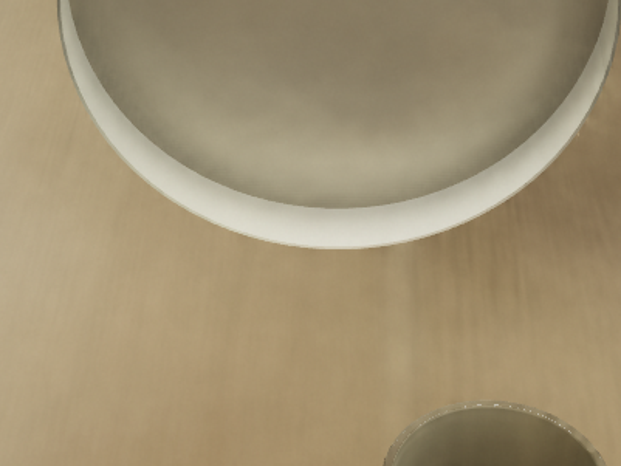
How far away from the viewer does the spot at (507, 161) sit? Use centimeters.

Approximately 15.3 centimetres.

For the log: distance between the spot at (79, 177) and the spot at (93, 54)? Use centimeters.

Approximately 36.8 centimetres.

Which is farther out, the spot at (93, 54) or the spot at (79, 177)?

The spot at (79, 177).

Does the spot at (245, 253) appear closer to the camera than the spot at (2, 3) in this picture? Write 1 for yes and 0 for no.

1

